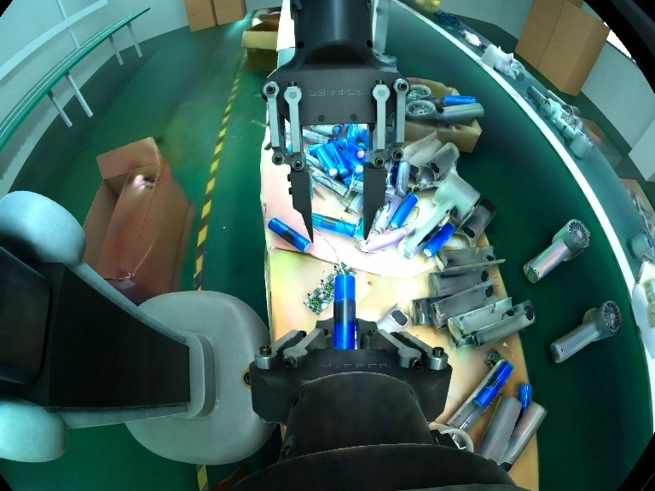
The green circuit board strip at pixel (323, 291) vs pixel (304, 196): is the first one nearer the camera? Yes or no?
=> no
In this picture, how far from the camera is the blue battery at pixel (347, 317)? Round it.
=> 0.21 metres.
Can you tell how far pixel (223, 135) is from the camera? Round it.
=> I'd estimate 1.54 metres.
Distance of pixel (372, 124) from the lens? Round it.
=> 0.18 metres or so.
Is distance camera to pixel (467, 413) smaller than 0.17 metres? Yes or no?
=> no
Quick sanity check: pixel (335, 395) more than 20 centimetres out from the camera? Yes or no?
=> no
